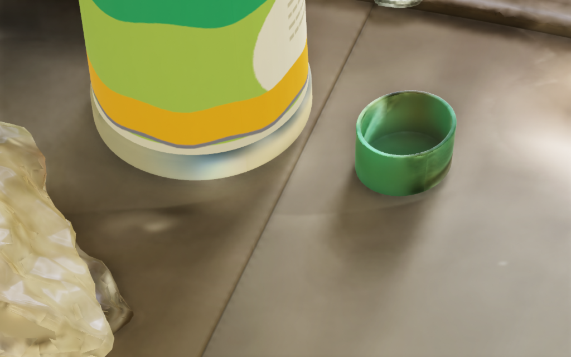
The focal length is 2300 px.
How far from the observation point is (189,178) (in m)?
0.990

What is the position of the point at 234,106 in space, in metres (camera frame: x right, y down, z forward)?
(-0.021, -0.030, 0.964)

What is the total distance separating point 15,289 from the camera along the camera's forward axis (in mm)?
843

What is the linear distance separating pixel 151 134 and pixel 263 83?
54 mm

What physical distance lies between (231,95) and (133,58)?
4.5cm

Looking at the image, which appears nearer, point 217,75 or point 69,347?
point 69,347

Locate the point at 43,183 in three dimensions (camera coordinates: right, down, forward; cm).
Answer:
(-9.8, 0.2, 93.2)

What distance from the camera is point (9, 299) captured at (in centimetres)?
83.6

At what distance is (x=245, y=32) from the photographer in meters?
0.938

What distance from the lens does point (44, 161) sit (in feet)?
3.079

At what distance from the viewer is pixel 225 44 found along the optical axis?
937 mm

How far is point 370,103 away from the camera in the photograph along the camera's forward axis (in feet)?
3.268

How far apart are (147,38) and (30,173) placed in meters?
0.072

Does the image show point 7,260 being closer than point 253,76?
Yes

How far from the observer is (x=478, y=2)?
106.7 centimetres

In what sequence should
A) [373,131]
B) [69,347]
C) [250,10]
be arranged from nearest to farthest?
1. [69,347]
2. [250,10]
3. [373,131]

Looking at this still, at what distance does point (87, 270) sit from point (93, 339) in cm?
3.9
